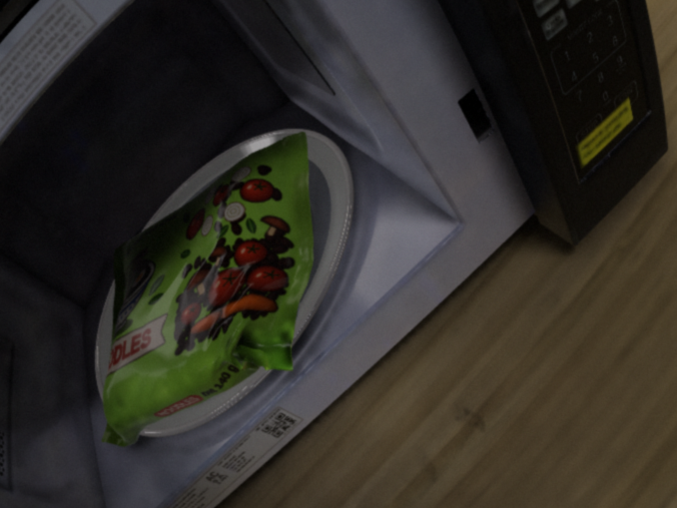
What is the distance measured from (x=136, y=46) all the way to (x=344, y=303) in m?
0.285

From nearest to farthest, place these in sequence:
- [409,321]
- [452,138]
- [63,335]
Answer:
[452,138] → [409,321] → [63,335]

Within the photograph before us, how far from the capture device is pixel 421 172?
231 millimetres

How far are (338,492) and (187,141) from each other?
1.057 feet

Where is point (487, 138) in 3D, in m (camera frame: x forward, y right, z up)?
(0.221, 0.067, 0.053)

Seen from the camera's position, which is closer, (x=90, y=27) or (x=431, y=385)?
(x=90, y=27)

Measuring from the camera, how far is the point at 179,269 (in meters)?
0.272

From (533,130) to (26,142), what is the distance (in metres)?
0.386

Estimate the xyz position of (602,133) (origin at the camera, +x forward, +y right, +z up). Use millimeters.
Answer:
(210, 121, 58)

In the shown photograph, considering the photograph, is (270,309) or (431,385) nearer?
(270,309)

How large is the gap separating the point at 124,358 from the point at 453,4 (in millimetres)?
238

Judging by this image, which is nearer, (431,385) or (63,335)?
(431,385)

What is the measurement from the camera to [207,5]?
1.167ft

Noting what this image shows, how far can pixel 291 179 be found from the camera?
0.906 ft

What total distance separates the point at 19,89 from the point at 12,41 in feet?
0.049

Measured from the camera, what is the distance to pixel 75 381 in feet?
1.167

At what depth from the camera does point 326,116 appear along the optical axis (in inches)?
13.55

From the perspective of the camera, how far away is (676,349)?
0.196m

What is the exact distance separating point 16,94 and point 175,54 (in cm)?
29.1

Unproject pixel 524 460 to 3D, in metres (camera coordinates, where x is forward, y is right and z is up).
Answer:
(0.211, 0.085, -0.096)

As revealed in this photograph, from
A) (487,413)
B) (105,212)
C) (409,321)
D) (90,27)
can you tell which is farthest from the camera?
(105,212)

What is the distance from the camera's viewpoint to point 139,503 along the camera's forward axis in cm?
26.2

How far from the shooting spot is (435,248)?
245 millimetres
